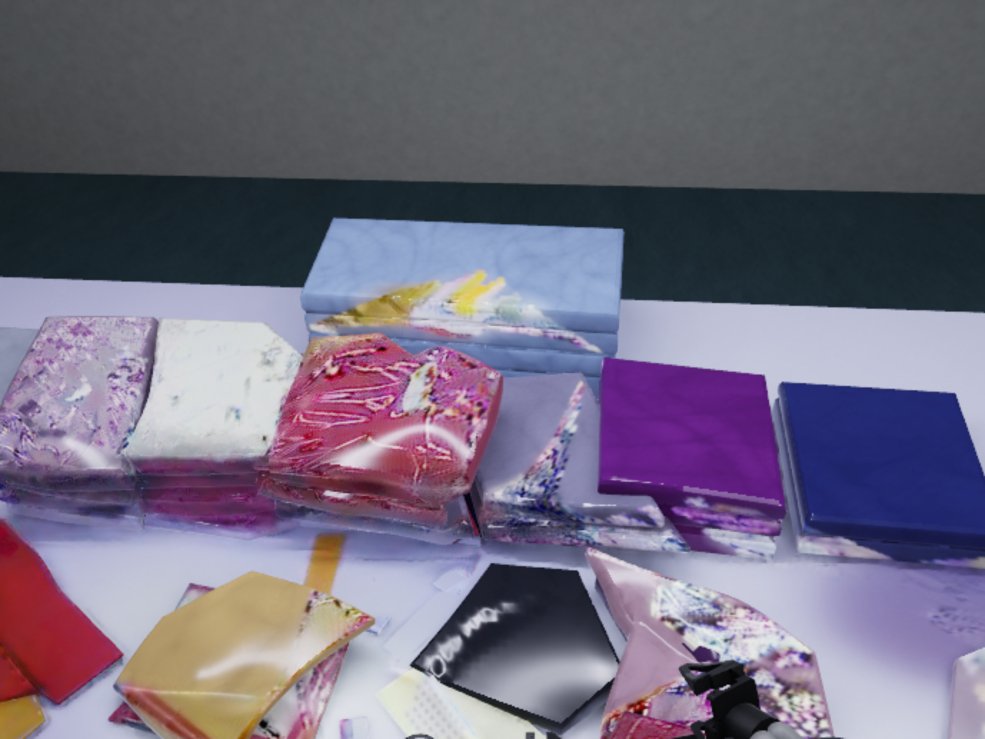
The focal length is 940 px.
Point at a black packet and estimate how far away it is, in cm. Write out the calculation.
Pixel: (556, 678)
Opposite edges: (459, 605), (616, 674)
Size in pixels = sqrt((616 - 459)**2 + (674 - 605)**2) = 171 px
Real size ~ 29.5 cm
Distance = focal length * real size / size in pixels = 940 * 29.5 / 171 = 162.2 cm
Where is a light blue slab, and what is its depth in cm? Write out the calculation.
Pixel: (543, 290)
Opposite edges: (313, 263), (621, 281)
Size in pixels = sqrt((621 - 313)**2 + (281 - 263)**2) = 309 px
Real size ~ 66.0 cm
Distance = focal length * real size / size in pixels = 940 * 66.0 / 309 = 200.8 cm
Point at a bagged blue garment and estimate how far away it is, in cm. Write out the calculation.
Pixel: (934, 498)
Opposite edges: (790, 459), (983, 471)
Size in pixels = sqrt((983 - 790)**2 + (471 - 459)**2) = 193 px
Real size ~ 33.7 cm
Distance = focal length * real size / size in pixels = 940 * 33.7 / 193 = 164.1 cm
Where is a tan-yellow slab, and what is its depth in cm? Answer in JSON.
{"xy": [216, 706], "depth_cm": 142.9}
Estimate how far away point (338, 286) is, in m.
1.961
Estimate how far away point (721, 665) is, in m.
1.159
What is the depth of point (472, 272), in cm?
198.1
